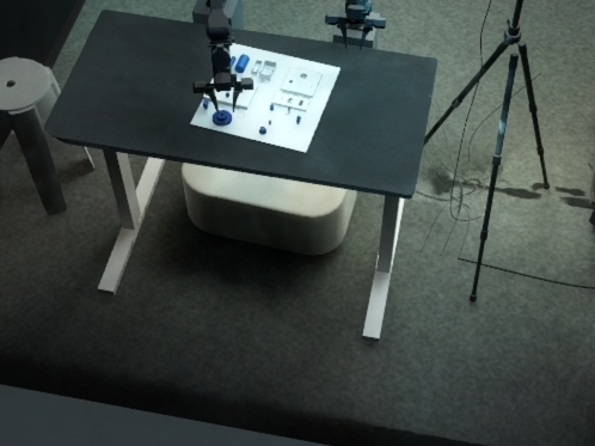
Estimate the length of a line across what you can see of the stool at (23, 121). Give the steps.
Physical span ≈ 60.0 cm
Edge pixels: (8, 57), (43, 206)
Apparent span = √((43 − 8)² + (206 − 57)²) = 153 px
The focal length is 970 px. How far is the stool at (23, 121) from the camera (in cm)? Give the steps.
Depth = focal length × physical span ÷ apparent span = 970 × 60.0 ÷ 153 = 380.4 cm
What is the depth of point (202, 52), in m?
3.26
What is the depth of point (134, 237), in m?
3.83
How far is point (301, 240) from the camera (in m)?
3.71
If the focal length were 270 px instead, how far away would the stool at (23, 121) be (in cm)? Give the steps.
Depth = focal length × physical span ÷ apparent span = 270 × 60.0 ÷ 153 = 105.9 cm
